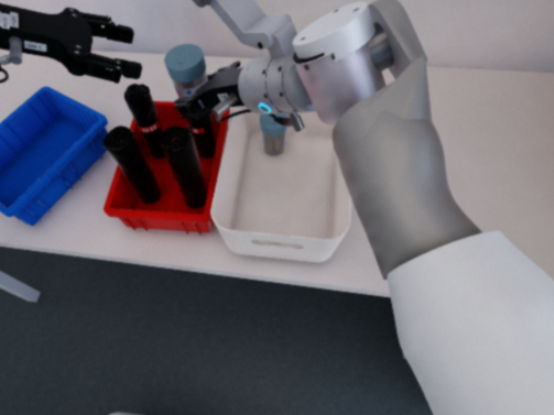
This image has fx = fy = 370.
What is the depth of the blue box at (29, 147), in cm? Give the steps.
Real size: about 17.8 cm
Edges: (2, 121), (70, 188)
Size in the image = sqrt((70 - 2)^2 + (188 - 121)^2) = 95 px
Depth = focal length * real size / size in the image = 370 * 17.8 / 95 = 69.3 cm
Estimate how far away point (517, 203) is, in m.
0.625
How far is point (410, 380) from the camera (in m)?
1.184
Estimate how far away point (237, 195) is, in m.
0.663
